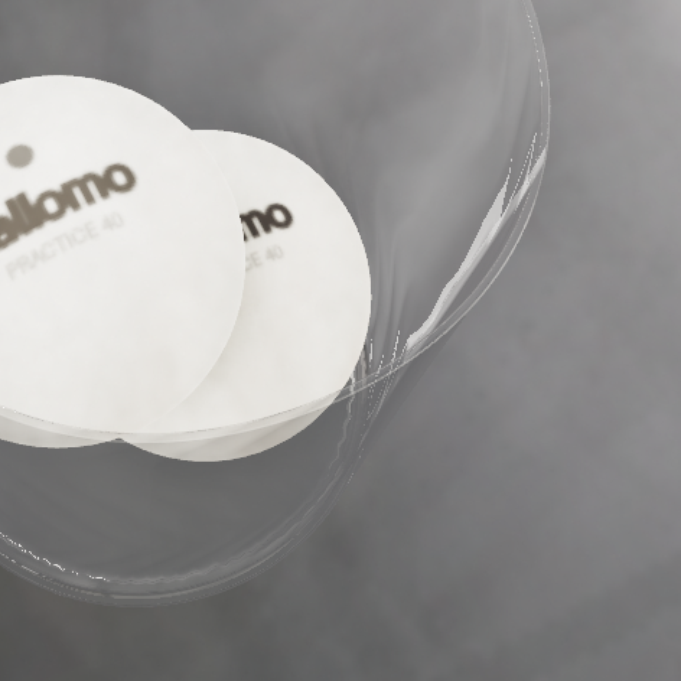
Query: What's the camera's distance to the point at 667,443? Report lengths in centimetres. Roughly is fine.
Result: 36 centimeters
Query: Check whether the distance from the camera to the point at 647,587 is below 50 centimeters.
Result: yep
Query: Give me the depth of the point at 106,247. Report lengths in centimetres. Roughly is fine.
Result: 28 centimeters
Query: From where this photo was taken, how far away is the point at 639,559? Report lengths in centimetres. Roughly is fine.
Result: 35 centimeters
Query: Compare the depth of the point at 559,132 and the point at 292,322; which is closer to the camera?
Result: the point at 292,322
